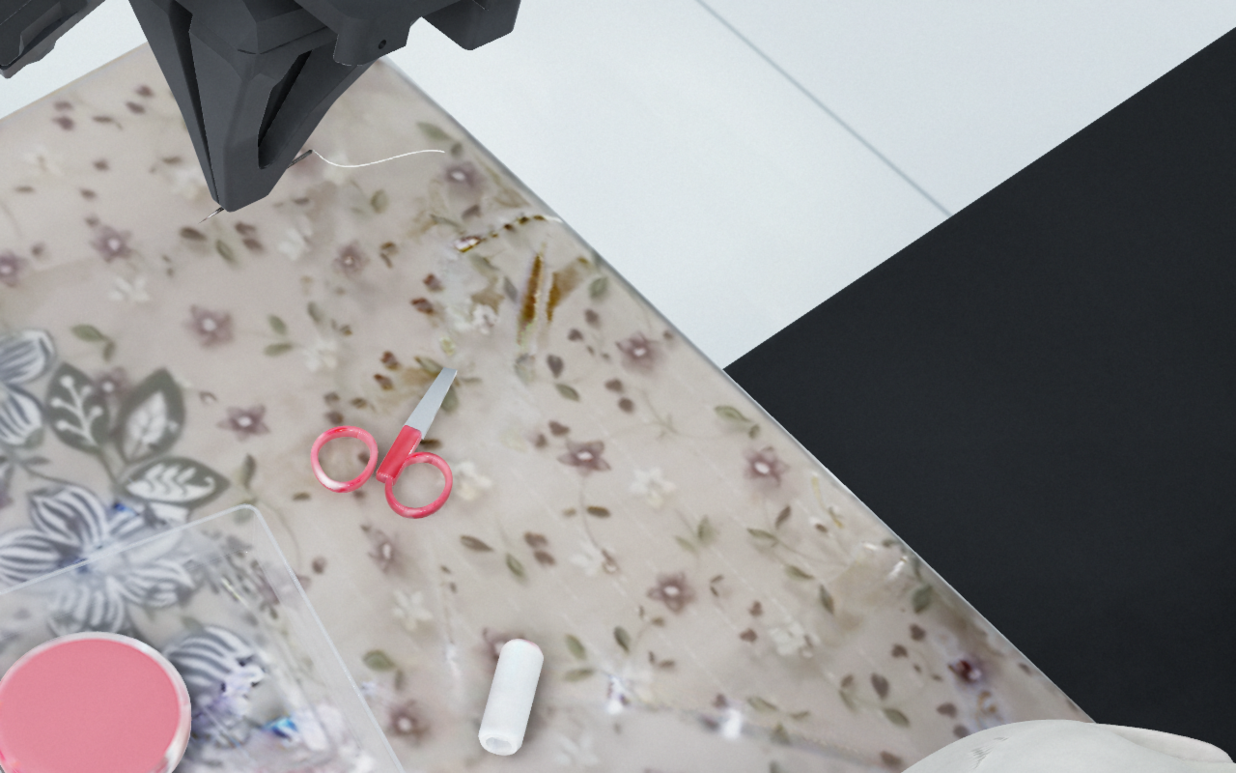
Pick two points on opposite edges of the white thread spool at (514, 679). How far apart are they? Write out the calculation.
Actual size ≈ 3.0 cm
Edges: (496, 754), (525, 639)
Size in pixels = √((525 - 496)² + (754 - 639)²) = 119 px
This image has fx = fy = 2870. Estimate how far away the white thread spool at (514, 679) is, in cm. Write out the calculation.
Depth = focal length × actual size / size in pixels = 2870 × 3.0 / 119 = 72.4 cm
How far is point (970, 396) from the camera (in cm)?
138.0
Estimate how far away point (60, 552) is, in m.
0.72
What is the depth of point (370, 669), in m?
0.71
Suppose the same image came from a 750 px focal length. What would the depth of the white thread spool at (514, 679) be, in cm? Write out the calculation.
Depth = focal length × actual size / size in pixels = 750 × 3.0 / 119 = 18.9 cm
